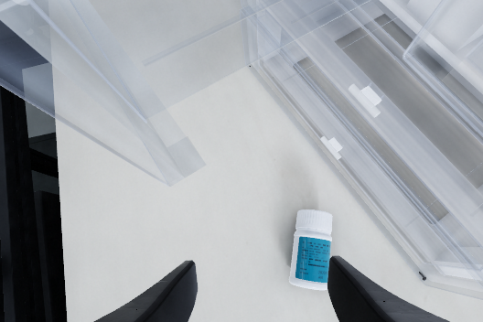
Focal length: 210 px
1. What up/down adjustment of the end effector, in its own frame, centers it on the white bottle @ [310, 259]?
down: 3.5 cm
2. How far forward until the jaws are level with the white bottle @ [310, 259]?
6.2 cm
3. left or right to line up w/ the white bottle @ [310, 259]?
right
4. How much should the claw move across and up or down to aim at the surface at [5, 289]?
left: 27.0 cm / down: 8.3 cm
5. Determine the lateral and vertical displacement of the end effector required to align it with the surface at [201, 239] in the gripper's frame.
left: 6.7 cm / down: 3.6 cm
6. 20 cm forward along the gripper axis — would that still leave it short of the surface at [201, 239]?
no
